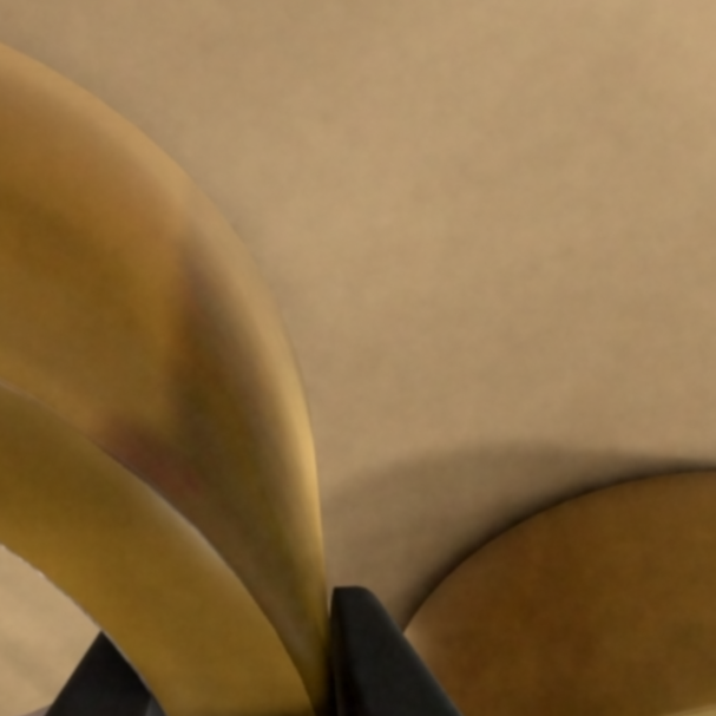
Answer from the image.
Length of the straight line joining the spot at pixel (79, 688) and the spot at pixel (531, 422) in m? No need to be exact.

Taking depth into account, the spot at pixel (79, 688) and the spot at pixel (531, 422) are 0.13 meters apart.

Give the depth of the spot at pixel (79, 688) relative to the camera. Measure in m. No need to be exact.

The spot at pixel (79, 688) is at a depth of 0.09 meters.

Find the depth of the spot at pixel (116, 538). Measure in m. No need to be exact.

Along the camera's viewing axis, the spot at pixel (116, 538) is 0.08 meters out.

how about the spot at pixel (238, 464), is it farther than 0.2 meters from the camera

no

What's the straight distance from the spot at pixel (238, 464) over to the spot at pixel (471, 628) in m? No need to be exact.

The spot at pixel (238, 464) and the spot at pixel (471, 628) are 0.12 meters apart.

